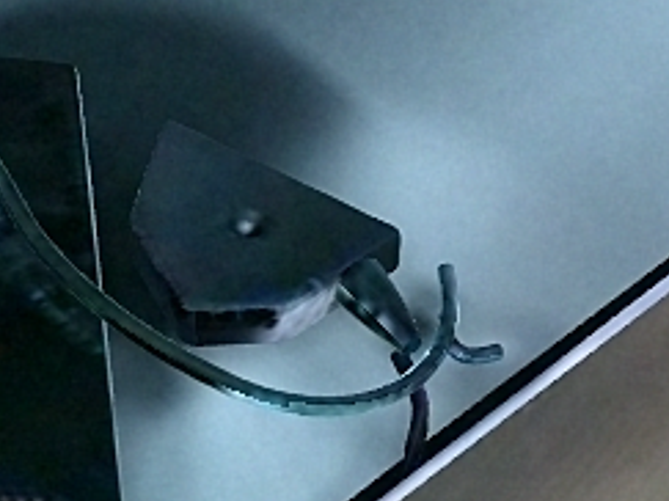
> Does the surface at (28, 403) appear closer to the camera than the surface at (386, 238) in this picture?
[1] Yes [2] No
1
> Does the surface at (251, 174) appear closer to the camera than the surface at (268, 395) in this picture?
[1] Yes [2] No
2
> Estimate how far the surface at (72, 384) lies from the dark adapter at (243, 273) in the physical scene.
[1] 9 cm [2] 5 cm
1
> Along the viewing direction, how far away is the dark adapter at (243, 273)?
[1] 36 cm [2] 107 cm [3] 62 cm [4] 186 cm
3
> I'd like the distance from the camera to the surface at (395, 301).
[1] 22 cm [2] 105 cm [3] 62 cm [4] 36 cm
3
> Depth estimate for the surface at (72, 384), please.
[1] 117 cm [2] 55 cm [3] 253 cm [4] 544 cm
2
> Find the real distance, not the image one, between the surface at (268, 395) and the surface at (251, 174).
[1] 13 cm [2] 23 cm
1
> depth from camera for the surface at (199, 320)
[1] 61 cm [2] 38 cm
1
